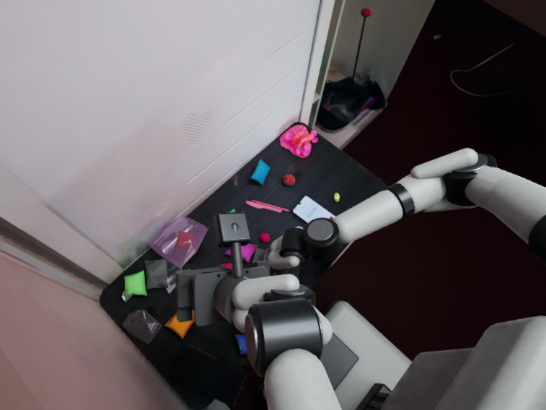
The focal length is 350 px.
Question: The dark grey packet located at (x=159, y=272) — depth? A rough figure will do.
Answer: 90 cm

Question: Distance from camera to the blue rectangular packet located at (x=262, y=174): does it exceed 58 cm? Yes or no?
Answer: Yes

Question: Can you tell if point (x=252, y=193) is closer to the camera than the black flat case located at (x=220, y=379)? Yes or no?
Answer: No

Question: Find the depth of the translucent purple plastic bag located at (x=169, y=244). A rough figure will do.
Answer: 90 cm

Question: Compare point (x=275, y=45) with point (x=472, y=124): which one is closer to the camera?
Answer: Point (x=275, y=45)

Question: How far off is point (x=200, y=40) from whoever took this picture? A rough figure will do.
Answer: 60 cm

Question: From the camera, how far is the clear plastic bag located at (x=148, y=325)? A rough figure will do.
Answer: 83 cm

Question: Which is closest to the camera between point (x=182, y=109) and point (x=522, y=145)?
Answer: Point (x=182, y=109)

